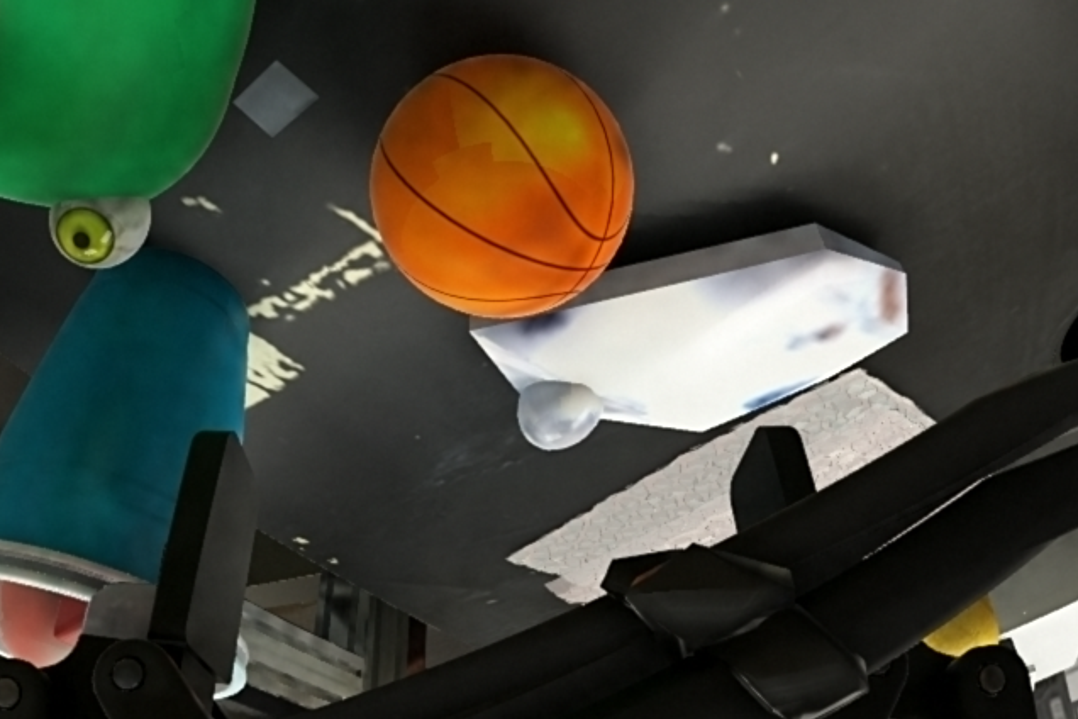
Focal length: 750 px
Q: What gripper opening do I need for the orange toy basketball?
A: 5.9cm
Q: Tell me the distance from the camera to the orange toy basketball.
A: 15.2cm
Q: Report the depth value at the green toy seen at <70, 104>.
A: 13.1cm
